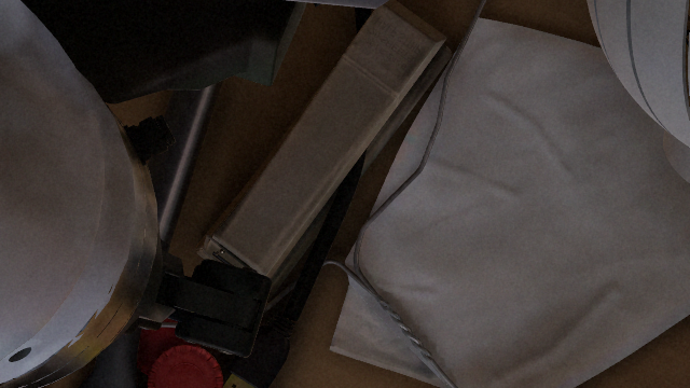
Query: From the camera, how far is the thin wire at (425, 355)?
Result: 600 millimeters
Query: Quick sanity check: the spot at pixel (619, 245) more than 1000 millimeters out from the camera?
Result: No
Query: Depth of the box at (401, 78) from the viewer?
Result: 570 millimeters
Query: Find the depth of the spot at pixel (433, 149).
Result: 614 millimeters
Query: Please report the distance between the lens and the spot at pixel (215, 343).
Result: 446 millimeters
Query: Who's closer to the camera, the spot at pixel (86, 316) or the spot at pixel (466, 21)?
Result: The spot at pixel (86, 316)
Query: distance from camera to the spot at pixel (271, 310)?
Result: 609 millimeters
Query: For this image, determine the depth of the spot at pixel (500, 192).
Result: 612 millimeters
